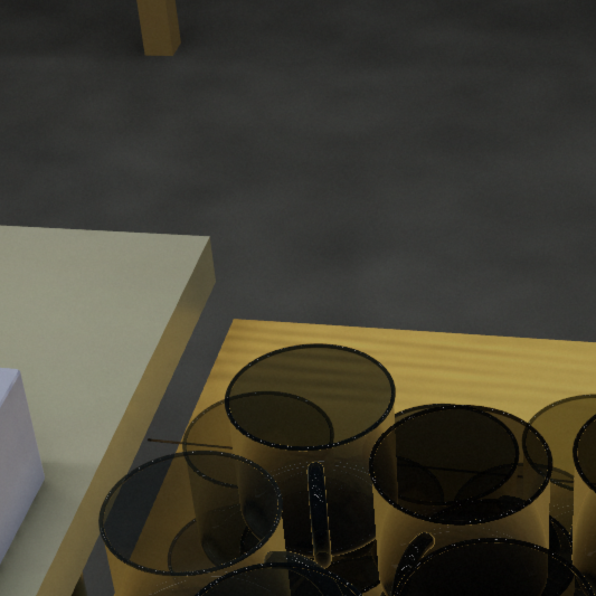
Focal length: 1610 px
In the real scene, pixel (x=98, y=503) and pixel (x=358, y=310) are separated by 5 ft, point to point.
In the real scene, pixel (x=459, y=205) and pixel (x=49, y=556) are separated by 6 ft, point to point.
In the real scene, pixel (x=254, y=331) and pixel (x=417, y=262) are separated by 5 ft, point to point.
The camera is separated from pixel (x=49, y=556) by 2 ft.
